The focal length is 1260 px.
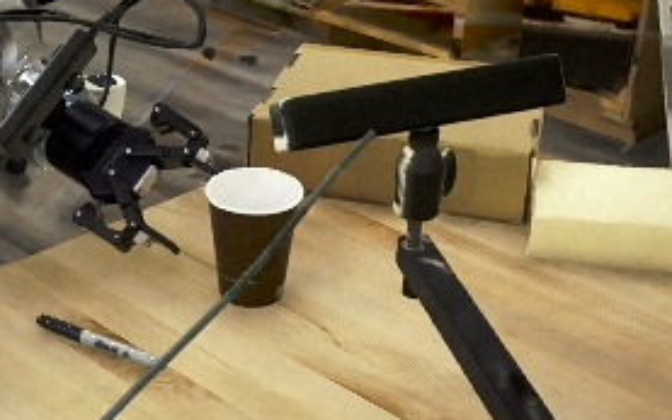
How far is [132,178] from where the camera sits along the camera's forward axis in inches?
46.46

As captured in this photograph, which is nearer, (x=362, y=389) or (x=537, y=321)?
(x=362, y=389)

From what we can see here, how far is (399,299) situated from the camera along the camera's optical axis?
1190 mm

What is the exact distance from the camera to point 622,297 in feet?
3.992

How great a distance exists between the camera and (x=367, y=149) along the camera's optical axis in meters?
1.332

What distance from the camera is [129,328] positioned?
3.669ft

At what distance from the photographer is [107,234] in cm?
116.1

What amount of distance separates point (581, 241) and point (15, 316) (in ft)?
1.798

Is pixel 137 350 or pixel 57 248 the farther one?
pixel 57 248

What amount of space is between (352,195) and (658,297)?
0.333m

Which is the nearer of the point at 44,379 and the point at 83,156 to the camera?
the point at 44,379

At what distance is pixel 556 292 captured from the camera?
3.997 ft

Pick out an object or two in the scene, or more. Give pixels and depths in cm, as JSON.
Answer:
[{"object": "grey pen", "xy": [103, 345], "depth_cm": 107.7}]

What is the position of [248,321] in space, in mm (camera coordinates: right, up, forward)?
(-79, -101, 1140)

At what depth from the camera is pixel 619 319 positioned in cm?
118.1

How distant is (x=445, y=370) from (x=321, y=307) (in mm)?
142

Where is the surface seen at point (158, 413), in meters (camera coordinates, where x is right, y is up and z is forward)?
(-0.142, -0.164, 1.009)

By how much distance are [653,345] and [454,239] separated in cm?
24.4
